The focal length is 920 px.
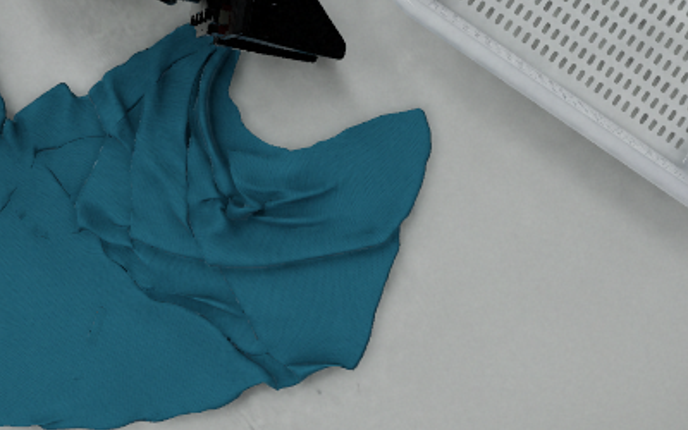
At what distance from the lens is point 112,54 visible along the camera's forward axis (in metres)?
0.766

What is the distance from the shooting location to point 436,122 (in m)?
0.774

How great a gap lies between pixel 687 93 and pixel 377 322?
324 millimetres

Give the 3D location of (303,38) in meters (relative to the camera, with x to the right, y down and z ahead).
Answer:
(-0.028, -0.123, 0.637)

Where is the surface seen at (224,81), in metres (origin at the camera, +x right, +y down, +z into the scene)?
(-0.100, -0.111, 0.764)

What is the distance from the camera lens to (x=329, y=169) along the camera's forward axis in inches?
30.39

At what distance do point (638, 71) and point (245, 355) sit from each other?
41.1cm

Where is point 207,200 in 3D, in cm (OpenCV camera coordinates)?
(-11.5, -1.2, 76.8)

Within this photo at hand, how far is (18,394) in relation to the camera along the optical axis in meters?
0.785

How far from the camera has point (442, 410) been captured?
0.793m

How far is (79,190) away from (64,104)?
0.239 feet

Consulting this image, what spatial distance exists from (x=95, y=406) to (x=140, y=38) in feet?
1.033

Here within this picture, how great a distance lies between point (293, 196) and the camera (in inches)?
30.08

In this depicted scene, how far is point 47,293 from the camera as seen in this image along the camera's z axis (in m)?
0.779

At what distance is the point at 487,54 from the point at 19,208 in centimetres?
40.8

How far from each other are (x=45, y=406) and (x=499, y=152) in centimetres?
44.4

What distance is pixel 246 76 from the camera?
2.523ft

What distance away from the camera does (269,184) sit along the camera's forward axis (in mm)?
770
